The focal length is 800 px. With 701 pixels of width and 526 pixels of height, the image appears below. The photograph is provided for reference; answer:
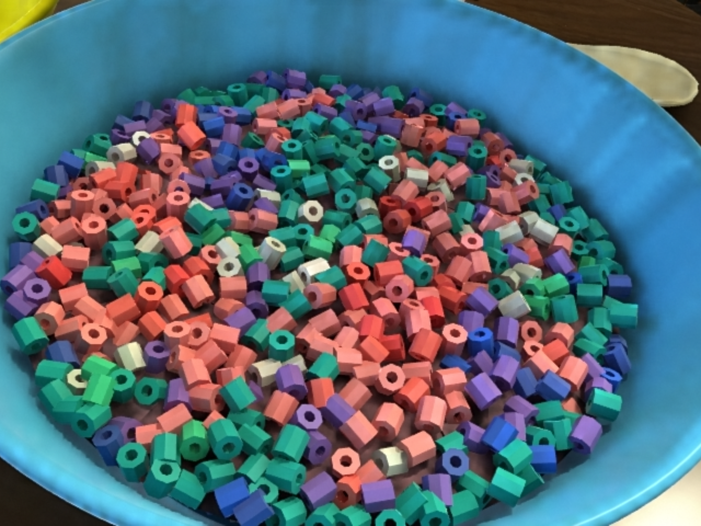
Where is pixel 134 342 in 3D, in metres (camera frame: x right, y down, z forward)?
(-0.043, 0.016, 0.157)

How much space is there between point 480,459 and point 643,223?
7.9 centimetres

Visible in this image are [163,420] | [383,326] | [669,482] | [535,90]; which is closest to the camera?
[669,482]

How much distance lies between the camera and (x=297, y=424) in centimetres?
14.7

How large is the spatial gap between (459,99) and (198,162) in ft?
0.268

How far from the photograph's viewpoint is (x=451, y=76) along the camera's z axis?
9.20 inches

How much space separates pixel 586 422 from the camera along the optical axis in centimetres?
15.5

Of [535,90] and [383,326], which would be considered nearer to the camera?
[383,326]

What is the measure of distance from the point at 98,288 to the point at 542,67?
0.437 feet

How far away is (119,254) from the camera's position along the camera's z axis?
0.172 metres

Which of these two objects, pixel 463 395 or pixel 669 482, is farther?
pixel 463 395

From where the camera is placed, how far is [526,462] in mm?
149

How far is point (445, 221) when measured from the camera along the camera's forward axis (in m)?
0.190

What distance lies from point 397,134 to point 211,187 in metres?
0.056

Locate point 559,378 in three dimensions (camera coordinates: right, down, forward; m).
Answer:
(0.042, 0.023, 0.161)

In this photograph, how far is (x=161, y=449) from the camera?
0.141 metres

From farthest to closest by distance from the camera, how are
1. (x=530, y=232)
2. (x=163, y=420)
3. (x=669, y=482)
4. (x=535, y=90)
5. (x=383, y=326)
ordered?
(x=535, y=90)
(x=530, y=232)
(x=383, y=326)
(x=163, y=420)
(x=669, y=482)

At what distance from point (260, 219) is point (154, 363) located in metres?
0.044

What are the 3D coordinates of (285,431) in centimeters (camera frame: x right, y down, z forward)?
(-1.2, 3.0, 14.3)

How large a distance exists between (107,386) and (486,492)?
7.2 centimetres

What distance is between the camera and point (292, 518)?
0.450 ft

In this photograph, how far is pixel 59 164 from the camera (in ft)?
0.632

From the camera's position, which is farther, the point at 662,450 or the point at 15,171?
the point at 15,171
